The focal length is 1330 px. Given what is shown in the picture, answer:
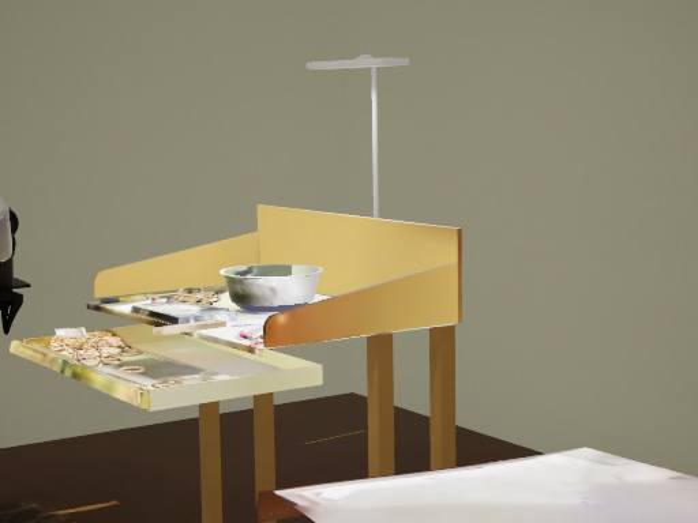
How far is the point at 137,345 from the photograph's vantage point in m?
3.149

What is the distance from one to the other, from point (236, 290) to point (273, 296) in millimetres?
90

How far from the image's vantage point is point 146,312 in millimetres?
2962

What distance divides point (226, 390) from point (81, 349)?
1.472 ft

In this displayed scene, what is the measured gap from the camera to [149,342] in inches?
125.10

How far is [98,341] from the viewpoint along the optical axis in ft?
9.523

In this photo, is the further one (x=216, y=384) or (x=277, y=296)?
(x=277, y=296)

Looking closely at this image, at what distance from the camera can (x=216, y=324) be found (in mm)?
2804

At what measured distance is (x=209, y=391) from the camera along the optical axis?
254.7cm

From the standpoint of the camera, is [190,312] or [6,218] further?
[190,312]

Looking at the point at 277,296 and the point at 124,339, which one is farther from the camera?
the point at 124,339

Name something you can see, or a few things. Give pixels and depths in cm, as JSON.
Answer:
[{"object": "long thin metal rod", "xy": [139, 297], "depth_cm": 318.8}, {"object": "steel bowl", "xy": [295, 292], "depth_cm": 297.9}]

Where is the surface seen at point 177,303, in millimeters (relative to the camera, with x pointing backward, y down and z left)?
(-3043, 95, 390)

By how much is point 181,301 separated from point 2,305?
606 mm

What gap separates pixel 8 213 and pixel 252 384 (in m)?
0.567

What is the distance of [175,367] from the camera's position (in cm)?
288.0

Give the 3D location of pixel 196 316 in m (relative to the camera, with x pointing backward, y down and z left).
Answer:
(-2.857, 0.118, 0.325)

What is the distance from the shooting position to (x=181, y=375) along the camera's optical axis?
2.793 meters
